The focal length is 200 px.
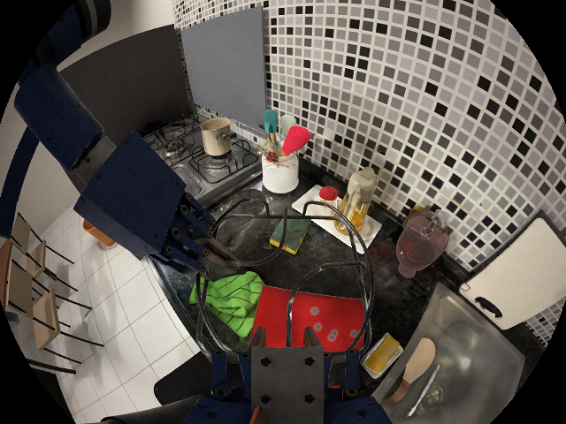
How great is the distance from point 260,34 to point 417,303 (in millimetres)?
877

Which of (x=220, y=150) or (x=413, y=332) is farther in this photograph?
(x=220, y=150)

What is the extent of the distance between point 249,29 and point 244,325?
0.83 m

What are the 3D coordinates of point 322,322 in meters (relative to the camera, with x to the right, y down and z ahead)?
(0.071, 0.201, 0.328)

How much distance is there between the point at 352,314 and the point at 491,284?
0.42 metres

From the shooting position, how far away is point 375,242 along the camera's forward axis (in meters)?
0.53

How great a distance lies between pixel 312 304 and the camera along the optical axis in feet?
1.15

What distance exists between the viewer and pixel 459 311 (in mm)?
386

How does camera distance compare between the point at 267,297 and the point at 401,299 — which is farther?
the point at 401,299

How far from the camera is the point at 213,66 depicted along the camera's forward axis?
701 mm

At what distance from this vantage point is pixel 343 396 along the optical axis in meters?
0.07

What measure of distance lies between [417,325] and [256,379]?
51.4cm

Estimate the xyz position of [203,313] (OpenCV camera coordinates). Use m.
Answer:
(-0.087, 0.111, 0.193)

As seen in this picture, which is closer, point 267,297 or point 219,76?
point 267,297

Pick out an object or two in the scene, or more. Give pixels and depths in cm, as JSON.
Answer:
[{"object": "white utensil crock", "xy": [283, 177], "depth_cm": 60.3}, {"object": "beige cutting board", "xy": [498, 282], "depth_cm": 29.1}, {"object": "stove burner", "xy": [179, 143], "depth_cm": 81.0}, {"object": "grey rectangular panel", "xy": [211, 62], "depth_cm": 68.9}, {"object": "pink soap dispenser", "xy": [426, 251], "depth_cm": 38.0}]

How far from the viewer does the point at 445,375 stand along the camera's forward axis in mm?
350

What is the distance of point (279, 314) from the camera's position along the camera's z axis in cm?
34.0

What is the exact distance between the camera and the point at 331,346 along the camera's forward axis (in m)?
0.30
